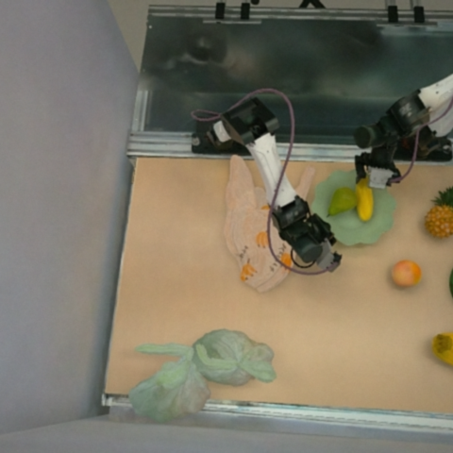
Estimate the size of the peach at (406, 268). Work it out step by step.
Actual size ≈ 7.6 cm
Opposite edges: (406, 259), (406, 287)
Apparent size = 287 − 259 = 28 px
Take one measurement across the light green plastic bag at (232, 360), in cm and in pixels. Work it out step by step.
Actual size ≈ 13.9 cm
Opposite edges: (230, 330), (235, 386)
Apparent size = √((235 − 230)² + (386 − 330)²) = 56 px
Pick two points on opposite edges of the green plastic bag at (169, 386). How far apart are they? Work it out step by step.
Actual size ≈ 18.8 cm
Opposite edges: (168, 343), (170, 420)
Apparent size = √((170 − 168)² + (420 − 343)²) = 77 px
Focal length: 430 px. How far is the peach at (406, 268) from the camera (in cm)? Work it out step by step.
Depth = focal length × actual size / apparent size = 430 × 7.6 / 28 = 116.7 cm
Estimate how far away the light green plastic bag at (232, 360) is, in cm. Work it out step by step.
Depth = focal length × actual size / apparent size = 430 × 13.9 / 56 = 106.7 cm
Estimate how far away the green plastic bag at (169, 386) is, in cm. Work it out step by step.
Depth = focal length × actual size / apparent size = 430 × 18.8 / 77 = 105.0 cm
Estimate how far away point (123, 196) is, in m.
1.380
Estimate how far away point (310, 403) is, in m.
1.143
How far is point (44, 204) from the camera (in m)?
0.916
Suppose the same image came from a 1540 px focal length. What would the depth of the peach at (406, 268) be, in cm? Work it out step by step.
Depth = focal length × actual size / apparent size = 1540 × 7.6 / 28 = 418.0 cm
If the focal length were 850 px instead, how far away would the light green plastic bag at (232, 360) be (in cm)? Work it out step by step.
Depth = focal length × actual size / apparent size = 850 × 13.9 / 56 = 211.0 cm
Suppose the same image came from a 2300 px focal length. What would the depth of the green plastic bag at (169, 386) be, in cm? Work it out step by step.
Depth = focal length × actual size / apparent size = 2300 × 18.8 / 77 = 561.6 cm
